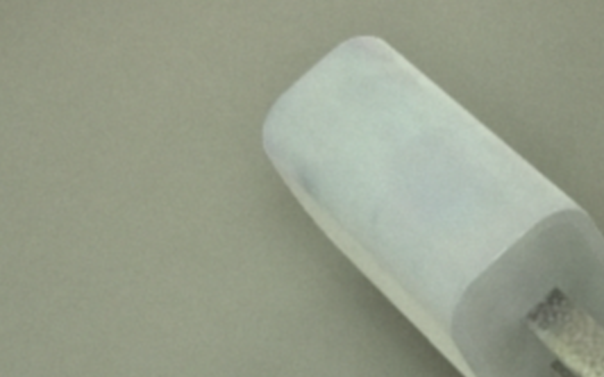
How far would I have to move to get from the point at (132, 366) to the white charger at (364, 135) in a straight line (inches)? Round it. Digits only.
3
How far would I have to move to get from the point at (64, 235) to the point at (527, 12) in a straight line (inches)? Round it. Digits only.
3
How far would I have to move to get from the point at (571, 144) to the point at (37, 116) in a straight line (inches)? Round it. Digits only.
4
